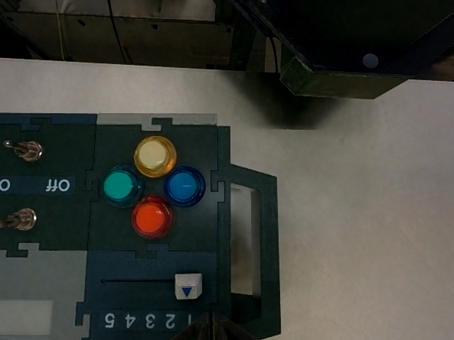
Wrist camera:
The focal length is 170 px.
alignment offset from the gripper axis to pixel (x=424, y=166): right 28 centimeters; up 12 centimeters
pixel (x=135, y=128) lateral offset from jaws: left 6 centimeters
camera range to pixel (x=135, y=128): 14 centimeters
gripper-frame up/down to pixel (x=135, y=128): up 14 centimeters
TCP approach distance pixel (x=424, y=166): 10 centimeters
